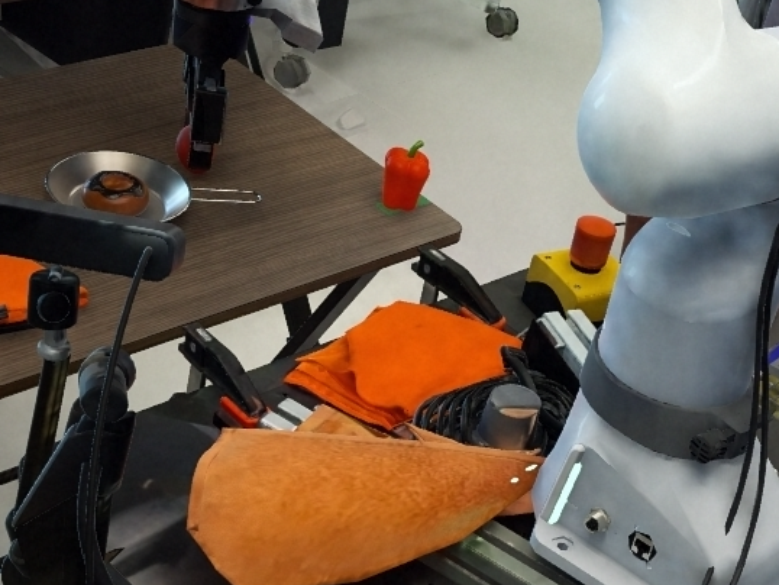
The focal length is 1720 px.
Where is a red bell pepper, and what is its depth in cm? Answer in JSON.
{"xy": [398, 167], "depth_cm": 174.0}
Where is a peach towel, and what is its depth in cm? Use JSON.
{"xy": [333, 527], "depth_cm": 120.7}
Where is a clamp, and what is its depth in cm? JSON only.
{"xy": [220, 367], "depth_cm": 136.2}
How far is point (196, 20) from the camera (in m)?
1.636
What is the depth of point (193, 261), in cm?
162.1
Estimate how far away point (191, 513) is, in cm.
116.6
